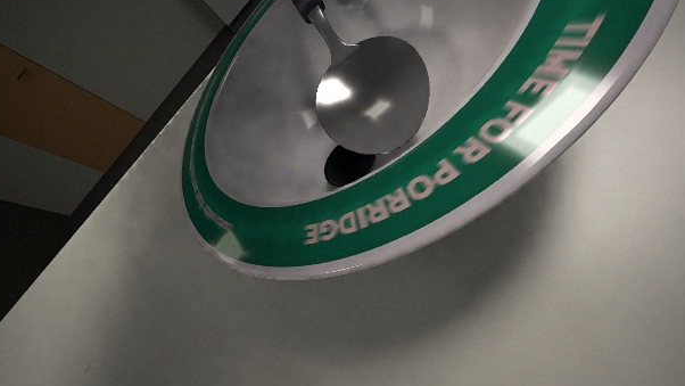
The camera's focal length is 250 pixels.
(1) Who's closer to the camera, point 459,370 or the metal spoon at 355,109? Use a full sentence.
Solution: In this photo, of point 459,370 and the metal spoon at 355,109, the one closer to the camera is point 459,370.
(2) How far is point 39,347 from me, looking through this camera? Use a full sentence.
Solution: The estimated depth of point 39,347 from the camera is 24.7 centimetres.
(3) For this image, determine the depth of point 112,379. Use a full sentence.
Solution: The distance from the camera to point 112,379 comes out to 16.0 centimetres.
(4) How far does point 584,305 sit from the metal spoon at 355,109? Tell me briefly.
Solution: Straight-line distance, the metal spoon at 355,109 to point 584,305: 9.3 centimetres.
